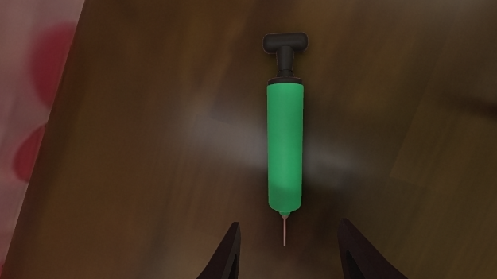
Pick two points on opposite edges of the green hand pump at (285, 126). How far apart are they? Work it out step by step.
True size ≈ 17.6 cm
Edges: (285, 32), (285, 245)
Size in pixels = 245 − 32 = 213 px
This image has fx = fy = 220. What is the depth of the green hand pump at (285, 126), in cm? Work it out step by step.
Depth = focal length × true size / size in pixels = 220 × 17.6 / 213 = 18.2 cm
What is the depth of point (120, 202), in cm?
22.7
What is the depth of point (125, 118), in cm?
21.4
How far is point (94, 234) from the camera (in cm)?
23.6
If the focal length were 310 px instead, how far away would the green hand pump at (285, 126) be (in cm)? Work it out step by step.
Depth = focal length × true size / size in pixels = 310 × 17.6 / 213 = 25.6 cm
